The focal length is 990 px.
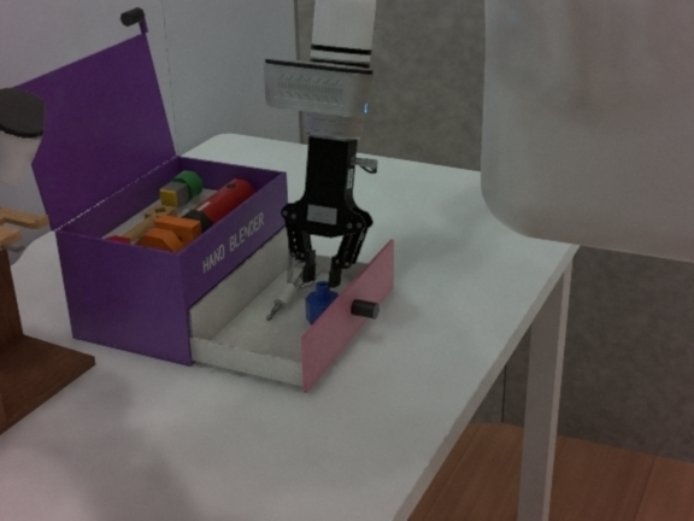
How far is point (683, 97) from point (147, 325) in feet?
1.838

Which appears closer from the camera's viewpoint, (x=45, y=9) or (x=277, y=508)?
(x=277, y=508)

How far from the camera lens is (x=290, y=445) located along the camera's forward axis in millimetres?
840

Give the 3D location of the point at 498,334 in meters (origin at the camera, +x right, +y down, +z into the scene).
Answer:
(0.151, 0.074, 0.994)

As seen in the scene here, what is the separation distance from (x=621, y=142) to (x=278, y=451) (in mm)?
397

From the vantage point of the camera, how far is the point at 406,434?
850 millimetres

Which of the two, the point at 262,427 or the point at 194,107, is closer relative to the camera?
the point at 262,427

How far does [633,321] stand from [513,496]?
15.76 inches

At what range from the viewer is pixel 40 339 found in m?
0.981

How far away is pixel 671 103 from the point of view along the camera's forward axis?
0.575 m

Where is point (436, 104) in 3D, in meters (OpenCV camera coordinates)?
(0.161, -0.279, 1.777)

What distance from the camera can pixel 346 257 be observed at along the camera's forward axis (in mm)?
967

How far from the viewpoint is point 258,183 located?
3.567ft

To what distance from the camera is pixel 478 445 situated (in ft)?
6.645

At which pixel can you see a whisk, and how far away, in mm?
[287, 291], 1029 mm

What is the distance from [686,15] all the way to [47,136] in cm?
61.6

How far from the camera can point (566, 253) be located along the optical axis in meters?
1.161

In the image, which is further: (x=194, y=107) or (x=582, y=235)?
(x=194, y=107)
